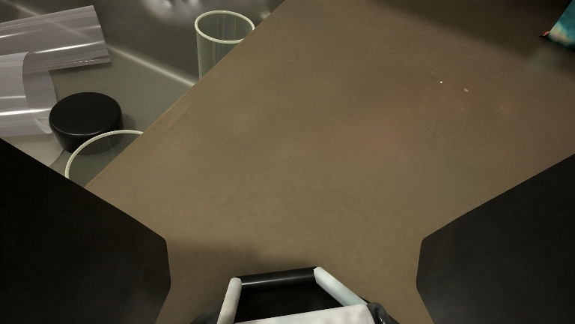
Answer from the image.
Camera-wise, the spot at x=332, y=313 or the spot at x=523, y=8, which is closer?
The spot at x=332, y=313.
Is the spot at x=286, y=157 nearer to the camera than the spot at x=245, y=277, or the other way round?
The spot at x=245, y=277.
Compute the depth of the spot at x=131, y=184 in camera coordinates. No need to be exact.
About 16 cm.
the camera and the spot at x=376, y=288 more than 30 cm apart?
Nope.
